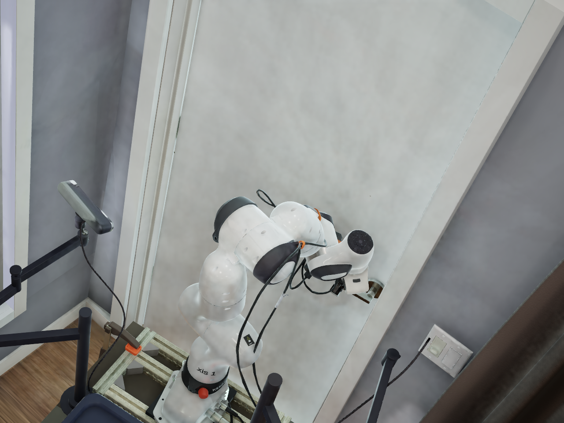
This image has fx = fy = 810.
> Depth-wise, which is further back, point (68, 408) or point (281, 316)?
point (281, 316)
> does point (147, 235) sit closer to the lens than point (269, 28) does
No
> What is the depth value of point (73, 53), in feet? Leave out the unit.
6.9
> i need the depth for point (432, 326)
Answer in feet. Leave out the unit.
6.8
> More than 10 ft between the camera and point (430, 410)?
No
